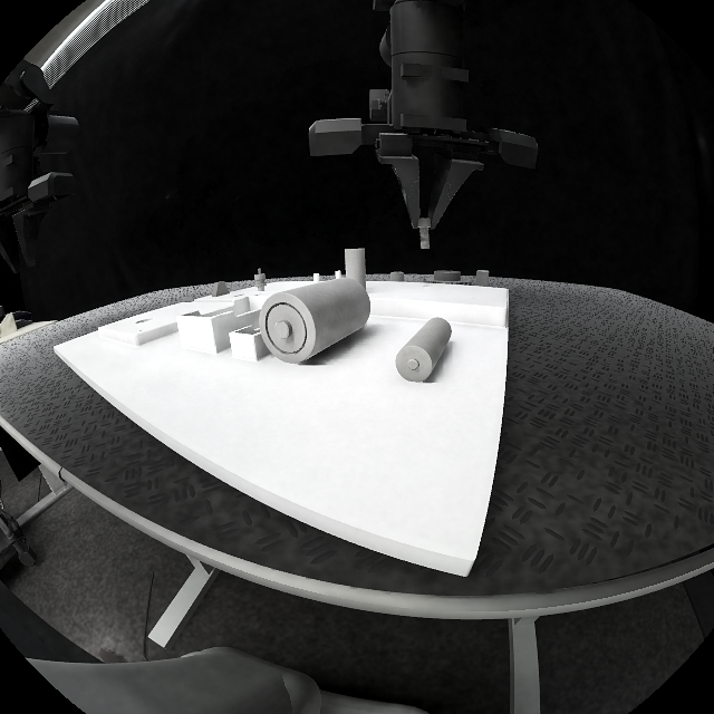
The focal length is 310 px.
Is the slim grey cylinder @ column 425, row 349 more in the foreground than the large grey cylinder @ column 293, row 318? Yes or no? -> Yes
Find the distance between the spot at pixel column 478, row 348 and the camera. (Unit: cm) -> Around 14.8 cm
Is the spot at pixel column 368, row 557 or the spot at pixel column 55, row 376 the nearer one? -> The spot at pixel column 368, row 557
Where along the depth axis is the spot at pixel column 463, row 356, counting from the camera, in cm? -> Around 13.9 cm
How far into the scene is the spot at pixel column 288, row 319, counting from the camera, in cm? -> Around 13.2 cm
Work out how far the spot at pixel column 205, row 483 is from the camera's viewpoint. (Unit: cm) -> Around 7.4 cm
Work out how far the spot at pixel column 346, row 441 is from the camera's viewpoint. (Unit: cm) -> Around 8.2 cm
